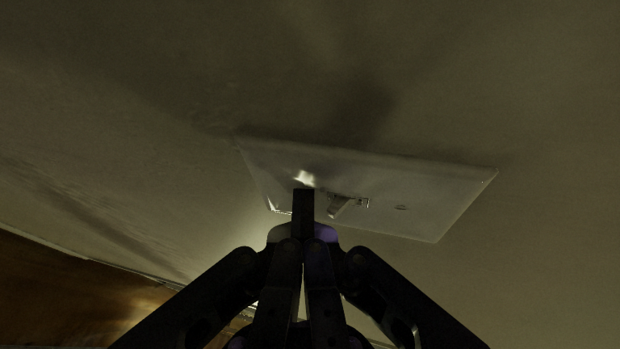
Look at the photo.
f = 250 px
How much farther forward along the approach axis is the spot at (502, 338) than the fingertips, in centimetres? Approx. 3.3 cm.
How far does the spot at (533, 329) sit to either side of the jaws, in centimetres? 26.2 cm right, approximately.
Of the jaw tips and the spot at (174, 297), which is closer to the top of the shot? The jaw tips are closer to the top edge than the spot at (174, 297).
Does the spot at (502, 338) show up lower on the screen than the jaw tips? Yes.
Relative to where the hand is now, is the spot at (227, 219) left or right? Left.
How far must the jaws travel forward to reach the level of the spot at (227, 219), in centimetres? Still 5.9 cm.
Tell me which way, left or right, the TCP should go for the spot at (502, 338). The spot at (502, 338)? right.
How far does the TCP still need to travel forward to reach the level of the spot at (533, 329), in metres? 0.008 m more.
